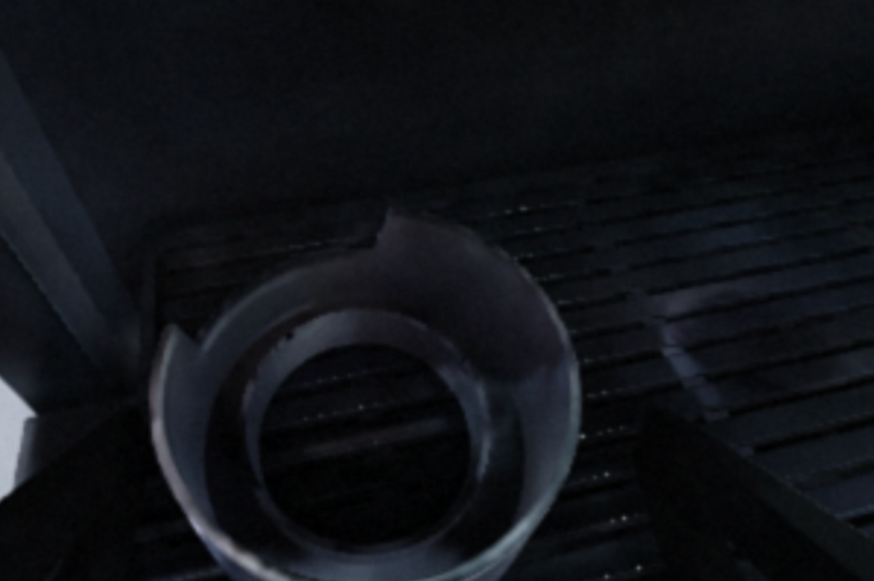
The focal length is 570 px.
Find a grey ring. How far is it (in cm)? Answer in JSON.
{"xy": [480, 322], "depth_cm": 12.8}
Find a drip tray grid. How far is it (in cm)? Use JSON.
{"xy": [852, 173], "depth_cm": 18.1}
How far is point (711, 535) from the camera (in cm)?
8.8
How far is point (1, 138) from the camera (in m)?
0.112
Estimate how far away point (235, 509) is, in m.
0.110
